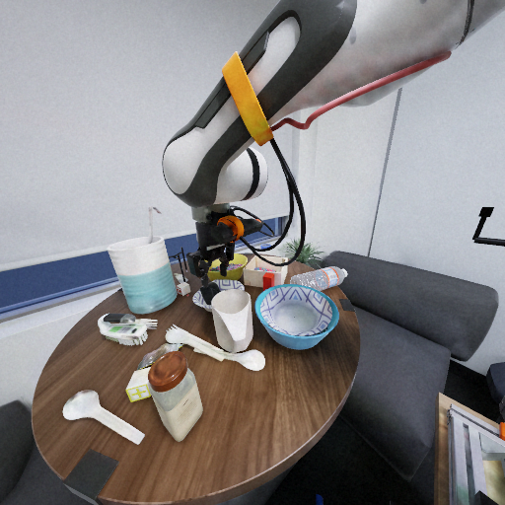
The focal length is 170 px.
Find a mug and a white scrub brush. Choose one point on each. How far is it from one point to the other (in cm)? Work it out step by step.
Mug: pixel (226, 307), depth ≈ 38.1 cm
White scrub brush: pixel (128, 330), depth ≈ 37.2 cm
Offset in the image plane ≈ 22.3 cm
Depth offset = 38.1 − 37.2 = 0.9 cm
Total distance = √(offset in the image plane² + depth offset²) = √(22.3² + 0.9²) = 22.3 cm
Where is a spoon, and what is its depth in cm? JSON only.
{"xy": [175, 334], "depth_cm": 37.7}
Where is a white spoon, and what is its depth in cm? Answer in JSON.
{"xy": [79, 405], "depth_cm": 26.1}
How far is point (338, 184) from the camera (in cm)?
150.1
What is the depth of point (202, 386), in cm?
28.2
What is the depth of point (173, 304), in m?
0.50
